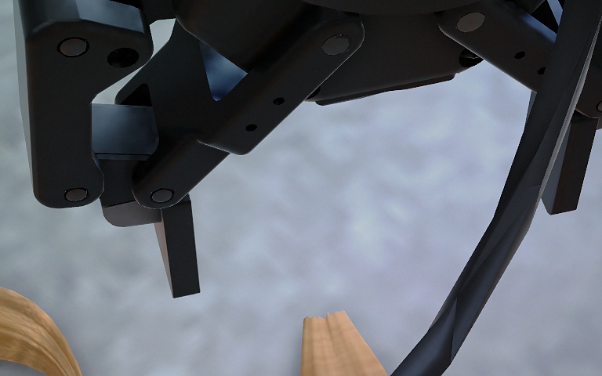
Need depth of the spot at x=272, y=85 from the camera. 30.9 cm
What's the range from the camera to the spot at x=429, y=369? 21.5 cm
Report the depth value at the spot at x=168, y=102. 33.1 cm
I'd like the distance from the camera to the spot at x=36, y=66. 29.3 cm
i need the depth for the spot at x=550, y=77 24.3 cm
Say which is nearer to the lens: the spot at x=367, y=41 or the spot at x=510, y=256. the spot at x=510, y=256
